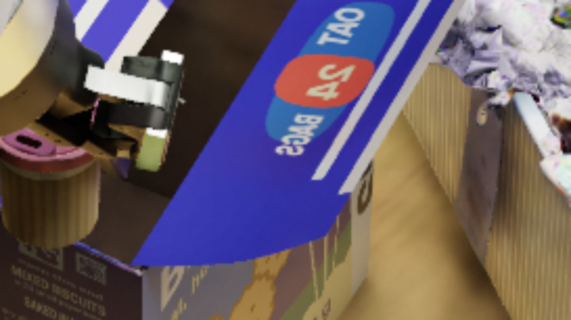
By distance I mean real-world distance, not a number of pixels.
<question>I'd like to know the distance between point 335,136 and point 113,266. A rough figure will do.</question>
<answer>Around 0.1 m, point to point.</answer>
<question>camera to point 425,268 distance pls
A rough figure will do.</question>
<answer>It's 2.4 m away.</answer>
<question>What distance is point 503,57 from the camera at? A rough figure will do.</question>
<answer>Approximately 2.3 m.</answer>
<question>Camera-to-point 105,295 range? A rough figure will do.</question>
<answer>Around 2.1 m.</answer>
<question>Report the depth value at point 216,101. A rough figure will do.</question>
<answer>I'd estimate 2.4 m.</answer>
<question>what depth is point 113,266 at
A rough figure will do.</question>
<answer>Its depth is about 2.1 m.</answer>
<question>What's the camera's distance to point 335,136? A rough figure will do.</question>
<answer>Maybe 2.1 m.</answer>
